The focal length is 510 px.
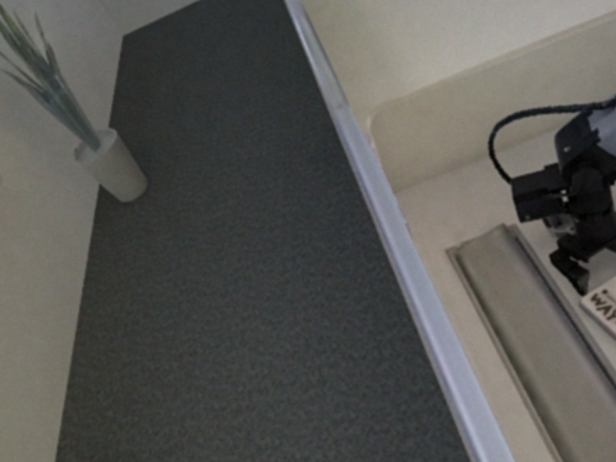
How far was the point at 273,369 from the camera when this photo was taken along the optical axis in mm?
1803

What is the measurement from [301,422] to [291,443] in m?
0.072

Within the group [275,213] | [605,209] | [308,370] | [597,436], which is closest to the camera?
[597,436]

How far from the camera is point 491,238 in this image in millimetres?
897

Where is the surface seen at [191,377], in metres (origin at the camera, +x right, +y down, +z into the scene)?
(-0.442, 0.559, 1.906)

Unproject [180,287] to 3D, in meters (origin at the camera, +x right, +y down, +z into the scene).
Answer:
(-0.564, 0.251, 2.242)

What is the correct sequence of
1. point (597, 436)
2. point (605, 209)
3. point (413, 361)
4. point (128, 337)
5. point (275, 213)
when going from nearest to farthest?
point (597, 436) → point (605, 209) → point (413, 361) → point (128, 337) → point (275, 213)

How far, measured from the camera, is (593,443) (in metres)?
0.649

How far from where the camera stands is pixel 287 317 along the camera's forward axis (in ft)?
6.328

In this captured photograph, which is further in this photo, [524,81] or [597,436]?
[524,81]

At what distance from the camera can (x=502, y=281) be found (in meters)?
0.846

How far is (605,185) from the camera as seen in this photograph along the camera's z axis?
0.697 m

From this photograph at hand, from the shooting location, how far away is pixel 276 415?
1683mm

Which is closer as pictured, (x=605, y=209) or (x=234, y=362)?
(x=605, y=209)

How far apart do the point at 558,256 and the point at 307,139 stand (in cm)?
193.5

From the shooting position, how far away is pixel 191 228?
2.475m

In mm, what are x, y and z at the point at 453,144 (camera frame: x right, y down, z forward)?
(300, -179, 1045)

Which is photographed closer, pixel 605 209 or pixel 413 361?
pixel 605 209

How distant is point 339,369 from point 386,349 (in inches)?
6.92

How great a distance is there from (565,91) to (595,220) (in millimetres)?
391

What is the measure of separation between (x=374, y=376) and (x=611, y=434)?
3.445 ft

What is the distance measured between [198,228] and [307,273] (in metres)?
0.695

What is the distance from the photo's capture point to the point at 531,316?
783mm
